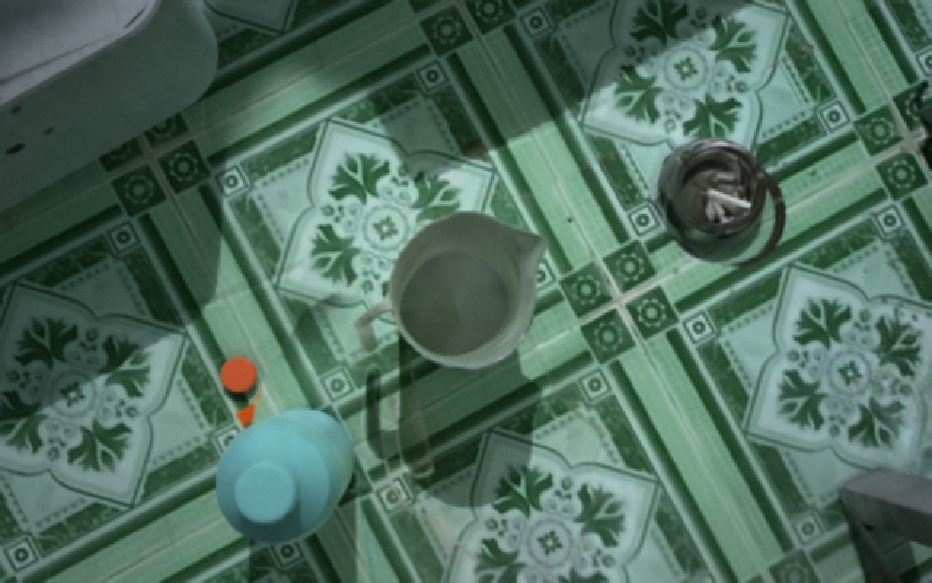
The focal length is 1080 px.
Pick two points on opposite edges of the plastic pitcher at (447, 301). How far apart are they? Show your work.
Physical span ≈ 11.6 cm
Opposite edges: (435, 362), (465, 211)
Span in the image = sqrt((465 - 435)^2 + (362 - 211)^2) = 154 px
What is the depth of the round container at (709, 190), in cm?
93.5
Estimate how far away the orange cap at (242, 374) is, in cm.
93.4
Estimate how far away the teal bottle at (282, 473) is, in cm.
74.0
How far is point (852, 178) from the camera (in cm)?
96.8
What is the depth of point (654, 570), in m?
0.94
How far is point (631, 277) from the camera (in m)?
0.95
